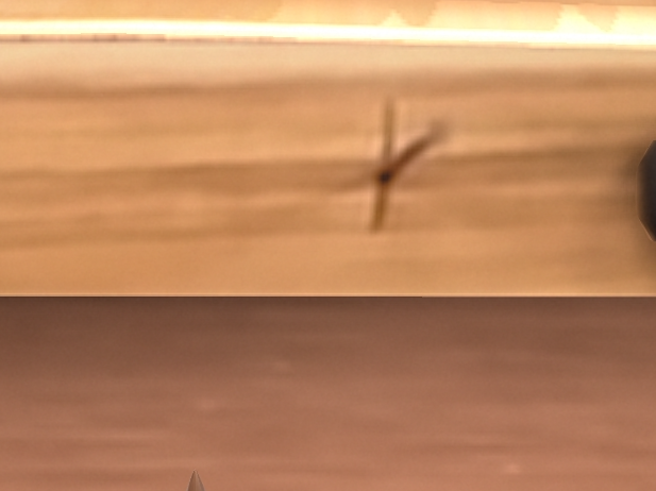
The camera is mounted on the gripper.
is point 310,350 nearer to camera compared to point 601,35 No
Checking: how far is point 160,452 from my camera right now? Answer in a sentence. Along the camera's viewing axis, point 160,452 is 168 mm out.
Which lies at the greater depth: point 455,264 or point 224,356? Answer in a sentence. In this photo, of point 455,264 and point 224,356, the more distant one is point 224,356.
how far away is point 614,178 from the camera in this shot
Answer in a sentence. In camera coordinates, point 614,178 has a depth of 132 mm.
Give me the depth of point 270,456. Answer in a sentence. The z-distance from the camera to point 270,456 is 169 mm.
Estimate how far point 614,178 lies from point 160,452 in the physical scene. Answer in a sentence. The estimated distance from point 614,178 to point 160,452 is 66 mm.
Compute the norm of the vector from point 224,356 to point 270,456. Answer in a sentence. The estimated distance from point 270,456 to point 224,356 is 16 mm.
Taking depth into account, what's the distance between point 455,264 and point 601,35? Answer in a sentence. Going straight from point 455,264 to point 601,35 covers 26 mm.
